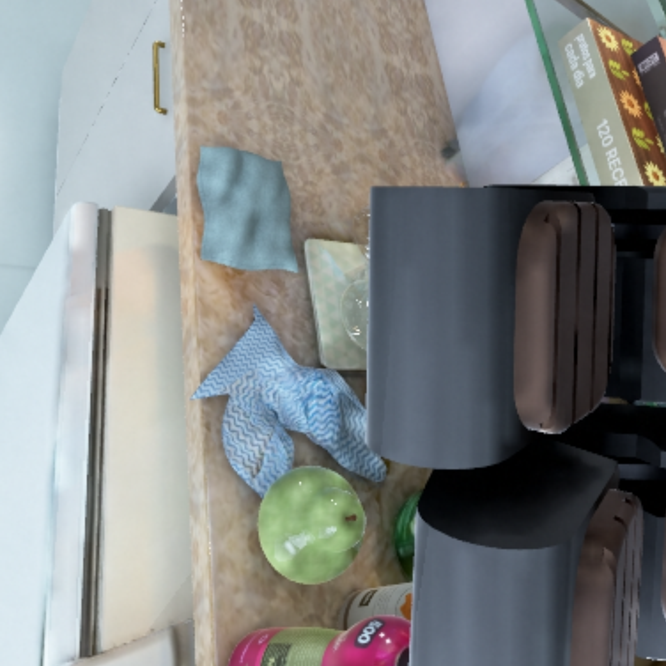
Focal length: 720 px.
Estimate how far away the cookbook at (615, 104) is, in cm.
54.8
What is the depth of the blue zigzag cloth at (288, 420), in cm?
75.0
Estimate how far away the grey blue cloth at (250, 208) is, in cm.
84.4
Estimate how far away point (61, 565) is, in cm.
63.5
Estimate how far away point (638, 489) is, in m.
0.075
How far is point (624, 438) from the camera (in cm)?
7.0
